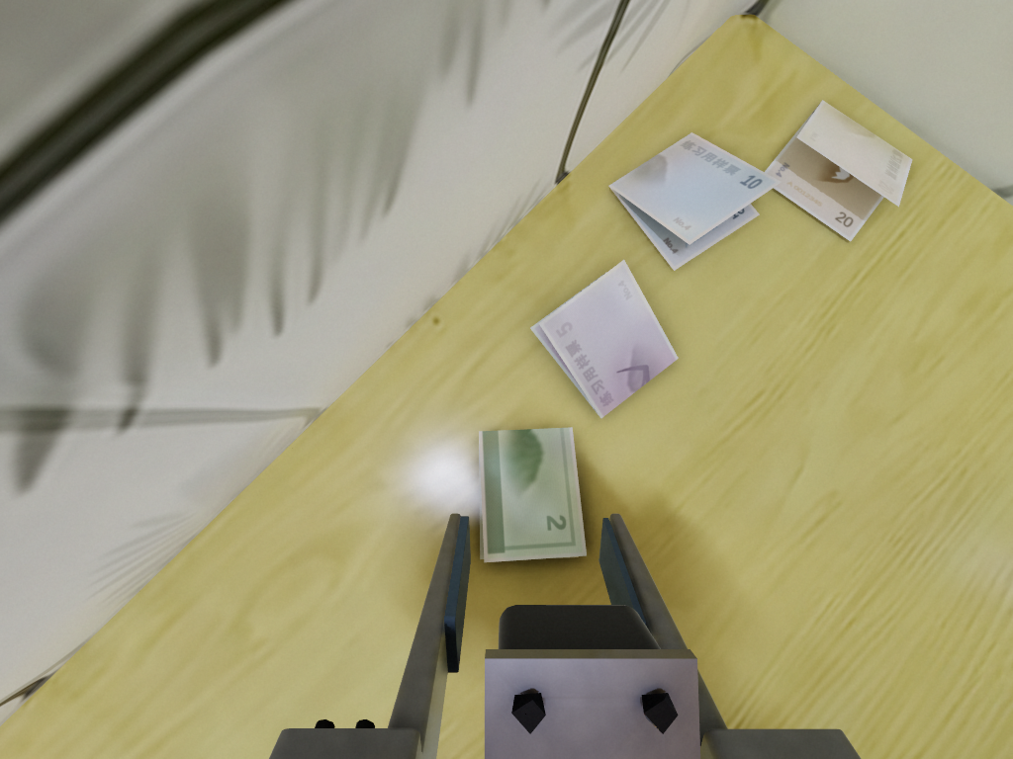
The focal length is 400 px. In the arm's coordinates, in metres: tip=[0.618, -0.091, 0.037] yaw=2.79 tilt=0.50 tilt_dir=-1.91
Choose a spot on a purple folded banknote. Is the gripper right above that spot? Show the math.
Purple folded banknote: pixel (616, 331)
Spot straight below the gripper: (527, 509)
Error right in the picture ≈ 0.050 m
Error up in the picture ≈ 0.096 m
Picture right, in the arm's axes = (cos(yaw), sin(yaw)) = (cos(2.79), sin(2.79)) = (-0.939, 0.344)
Picture up, in the arm's axes = (-sin(yaw), cos(yaw)) = (-0.344, -0.939)
Move = error right × picture right + error up × picture up = 0.050 × (-0.939, 0.344) + 0.096 × (-0.344, -0.939) = (-0.080, -0.073) m
Target = tip + move = (0.618, -0.091) + (-0.080, -0.073) = (0.538, -0.164) m
Distance to move = √((-0.080)² + (-0.073)²) = 0.108 m
Lined up (within 0.02 m)? 0.108 ≥ 0.02, so no
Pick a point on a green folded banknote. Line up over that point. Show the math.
Green folded banknote: pixel (523, 474)
Spot straight below the gripper: (527, 509)
Error right in the picture ≈ -0.002 m
Error up in the picture ≈ 0.019 m
Picture right, in the arm's axes = (cos(yaw), sin(yaw)) = (cos(2.79), sin(2.79)) = (-0.939, 0.344)
Picture up, in the arm's axes = (-sin(yaw), cos(yaw)) = (-0.344, -0.939)
Move = error right × picture right + error up × picture up = -0.002 × (-0.939, 0.344) + 0.019 × (-0.344, -0.939) = (-0.005, -0.019) m
Target = tip + move = (0.618, -0.091) + (-0.005, -0.019) = (0.613, -0.110) m
Distance to move = √((-0.005)² + (-0.019)²) = 0.01965 m
Lined up before moving (within 0.02 m)? 0.01965 < 0.02, so yes
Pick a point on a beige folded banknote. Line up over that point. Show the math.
Beige folded banknote: pixel (830, 184)
Spot straight below the gripper: (527, 509)
Error right in the picture ≈ 0.192 m
Error up in the picture ≈ 0.195 m
Picture right, in the arm's axes = (cos(yaw), sin(yaw)) = (cos(2.79), sin(2.79)) = (-0.939, 0.344)
Picture up, in the arm's axes = (-sin(yaw), cos(yaw)) = (-0.344, -0.939)
Move = error right × picture right + error up × picture up = 0.192 × (-0.939, 0.344) + 0.195 × (-0.344, -0.939) = (-0.247, -0.117) m
Target = tip + move = (0.618, -0.091) + (-0.247, -0.117) = (0.371, -0.208) m
Distance to move = √((-0.247)² + (-0.117)²) = 0.273 m
Lined up before moving (within 0.02 m)? 0.273 ≥ 0.02, so no
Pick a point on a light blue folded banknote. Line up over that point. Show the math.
Light blue folded banknote: pixel (687, 177)
Spot straight below the gripper: (527, 509)
Error right in the picture ≈ 0.097 m
Error up in the picture ≈ 0.193 m
Picture right, in the arm's axes = (cos(yaw), sin(yaw)) = (cos(2.79), sin(2.79)) = (-0.939, 0.344)
Picture up, in the arm's axes = (-sin(yaw), cos(yaw)) = (-0.344, -0.939)
Move = error right × picture right + error up × picture up = 0.097 × (-0.939, 0.344) + 0.193 × (-0.344, -0.939) = (-0.157, -0.148) m
Target = tip + move = (0.618, -0.091) + (-0.157, -0.148) = (0.461, -0.239) m
Distance to move = √((-0.157)² + (-0.148)²) = 0.216 m
Lined up before moving (within 0.02 m)? 0.216 ≥ 0.02, so no
